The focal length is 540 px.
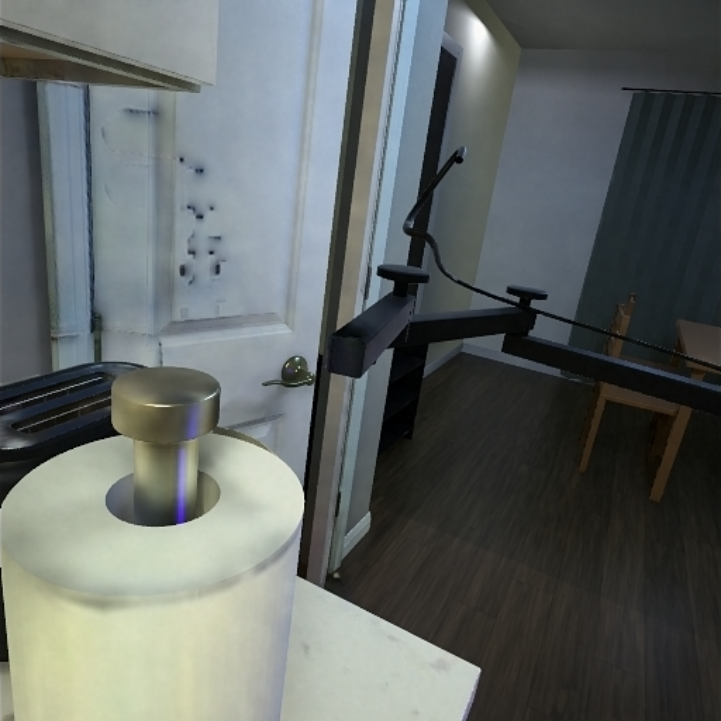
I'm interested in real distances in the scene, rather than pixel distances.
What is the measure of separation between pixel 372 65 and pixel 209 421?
1.00 meters

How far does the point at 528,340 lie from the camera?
1.823 ft

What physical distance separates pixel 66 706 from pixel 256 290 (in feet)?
2.83

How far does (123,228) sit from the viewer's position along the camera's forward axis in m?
0.79

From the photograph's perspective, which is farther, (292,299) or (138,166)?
(292,299)

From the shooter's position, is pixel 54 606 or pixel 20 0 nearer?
pixel 54 606

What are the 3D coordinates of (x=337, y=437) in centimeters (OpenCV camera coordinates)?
(-5.4, 17.7, 124.8)

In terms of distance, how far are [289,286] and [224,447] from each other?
0.83 meters

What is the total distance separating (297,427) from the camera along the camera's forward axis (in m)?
1.17

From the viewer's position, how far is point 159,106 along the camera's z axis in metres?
0.78

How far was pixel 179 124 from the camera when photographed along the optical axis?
31.50 inches

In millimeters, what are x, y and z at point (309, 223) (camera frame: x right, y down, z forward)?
(-97, -259, 1020)

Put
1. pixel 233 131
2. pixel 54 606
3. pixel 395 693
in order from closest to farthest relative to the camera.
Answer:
pixel 54 606
pixel 395 693
pixel 233 131

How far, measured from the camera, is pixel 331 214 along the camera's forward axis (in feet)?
3.45

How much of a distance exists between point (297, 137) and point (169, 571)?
917mm

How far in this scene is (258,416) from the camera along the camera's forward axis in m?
1.08

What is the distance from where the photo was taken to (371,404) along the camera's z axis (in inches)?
74.34
